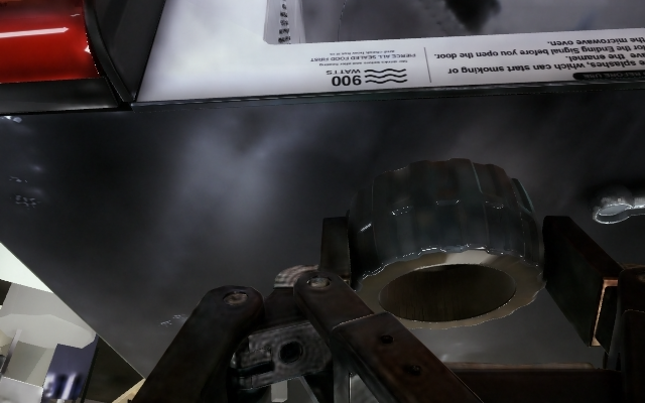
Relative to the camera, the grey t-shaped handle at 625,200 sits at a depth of 20.9 cm.
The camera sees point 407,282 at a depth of 17.8 cm.
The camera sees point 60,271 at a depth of 27.6 cm.
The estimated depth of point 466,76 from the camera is 17.9 cm.
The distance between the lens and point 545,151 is 19.9 cm.
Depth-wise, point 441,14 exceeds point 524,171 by 20.3 cm.
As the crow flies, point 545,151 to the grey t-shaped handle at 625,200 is 4.2 cm.
